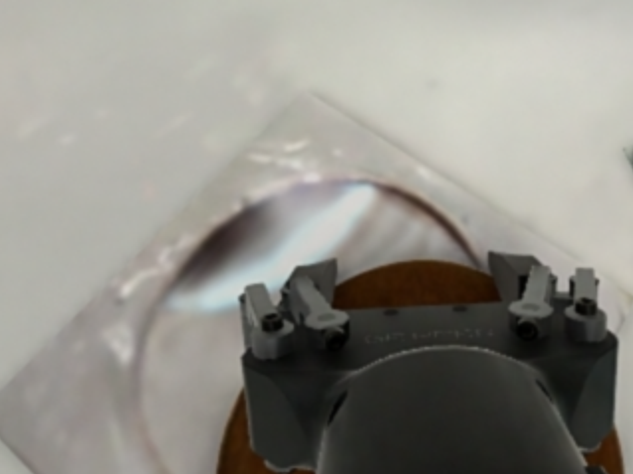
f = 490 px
Checking: how far is the surface at (34,151) from my camera right now? Measure in meters.

0.306 meters

Checking: how far is the surface at (64,34) from my camera right now? Measure in meters.

0.335 meters

Checking: how far is the surface at (534,231) from my camera right now? Measure in meters.

0.235 meters

Checking: how far is the surface at (165,181) from my camera right now? Measure in meters.

0.284 meters

Checking: how far is the surface at (145,244) from my camera right now? Measure in meters.

0.273 meters

Checking: how far is the surface at (614,54) from my camera right now? Measure in meters.

0.263 meters

More than 0.7 meters between the camera and the surface at (14,149)? Write 1 for yes and 0 for no.

0

I'd like to know the distance between the surface at (165,181) and the surface at (614,54). Measure in meters.

0.272 meters

